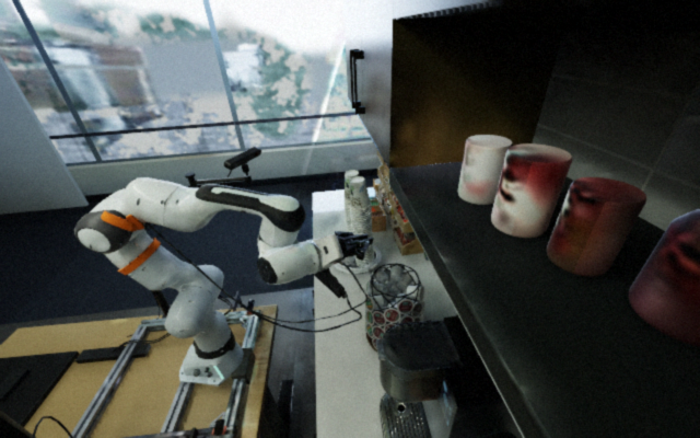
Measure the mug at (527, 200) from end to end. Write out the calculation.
Actual span ~ 14.1 cm
Endpoints: (518, 237), (542, 144)
Span in the image = sqrt((542 - 518)**2 + (237 - 144)**2) = 96 px
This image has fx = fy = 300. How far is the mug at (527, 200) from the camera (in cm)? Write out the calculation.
Distance = focal length * actual span / span in the image = 300 * 14.1 / 96 = 44.1 cm
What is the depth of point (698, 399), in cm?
25.4
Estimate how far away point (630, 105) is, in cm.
48.3
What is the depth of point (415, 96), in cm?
62.9
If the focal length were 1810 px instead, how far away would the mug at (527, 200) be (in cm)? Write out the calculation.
Distance = focal length * actual span / span in the image = 1810 * 14.1 / 96 = 265.8 cm
